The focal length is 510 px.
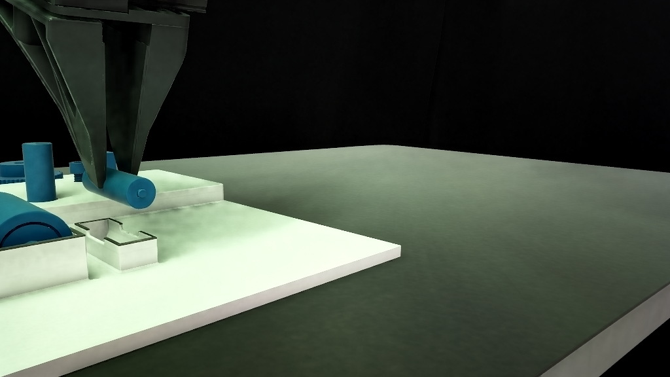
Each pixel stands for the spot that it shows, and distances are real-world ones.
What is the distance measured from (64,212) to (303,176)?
286 mm

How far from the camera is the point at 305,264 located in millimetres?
245

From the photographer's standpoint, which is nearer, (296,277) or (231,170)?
(296,277)

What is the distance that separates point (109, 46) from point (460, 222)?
24.6cm

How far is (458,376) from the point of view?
159mm

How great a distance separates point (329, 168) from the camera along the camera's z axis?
0.627 metres

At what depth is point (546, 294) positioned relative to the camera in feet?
0.748

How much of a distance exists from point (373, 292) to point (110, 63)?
172 millimetres

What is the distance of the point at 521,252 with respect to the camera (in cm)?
28.9

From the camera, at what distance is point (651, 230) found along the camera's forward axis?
343mm

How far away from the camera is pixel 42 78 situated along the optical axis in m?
0.246

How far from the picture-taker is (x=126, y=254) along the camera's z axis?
231 mm

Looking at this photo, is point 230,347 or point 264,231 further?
point 264,231

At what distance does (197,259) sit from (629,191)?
43.1 cm

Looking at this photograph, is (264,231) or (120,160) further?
(264,231)

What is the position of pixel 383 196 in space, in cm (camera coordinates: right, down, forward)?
(4.3, 0.7, 45.1)

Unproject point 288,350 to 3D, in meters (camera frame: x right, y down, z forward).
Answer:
(-0.016, 0.056, 0.174)

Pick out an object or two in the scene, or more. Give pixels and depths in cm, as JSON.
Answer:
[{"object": "thin blue rod", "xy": [141, 197], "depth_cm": 23.3}]
